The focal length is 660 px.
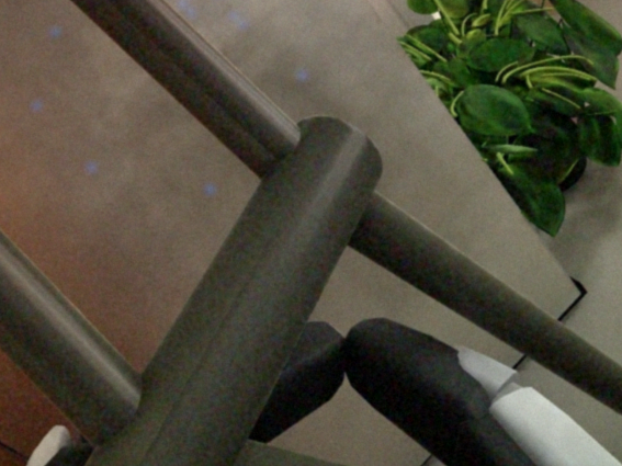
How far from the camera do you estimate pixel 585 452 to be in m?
0.10

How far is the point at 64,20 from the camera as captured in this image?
771 millimetres

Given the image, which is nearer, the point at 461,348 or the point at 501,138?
the point at 461,348

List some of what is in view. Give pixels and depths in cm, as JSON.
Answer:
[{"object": "green leafy plant", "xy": [523, 143], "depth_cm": 113.9}]

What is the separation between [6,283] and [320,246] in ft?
0.13

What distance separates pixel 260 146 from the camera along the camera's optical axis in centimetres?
9.6

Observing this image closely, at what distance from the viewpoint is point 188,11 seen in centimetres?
81.4

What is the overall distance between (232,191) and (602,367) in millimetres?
784

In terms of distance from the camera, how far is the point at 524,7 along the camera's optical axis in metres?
1.34

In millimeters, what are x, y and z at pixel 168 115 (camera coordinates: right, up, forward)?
(-180, 149, 844)

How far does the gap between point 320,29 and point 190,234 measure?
1.064ft

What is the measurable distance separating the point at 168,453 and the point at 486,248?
104.9 cm

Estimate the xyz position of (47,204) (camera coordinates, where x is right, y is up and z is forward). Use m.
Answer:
(-0.325, 0.035, 0.826)

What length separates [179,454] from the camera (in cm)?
7.5

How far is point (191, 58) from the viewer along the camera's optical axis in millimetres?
95

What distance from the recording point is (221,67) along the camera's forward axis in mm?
96

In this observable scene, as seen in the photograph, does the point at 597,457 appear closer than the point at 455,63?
Yes
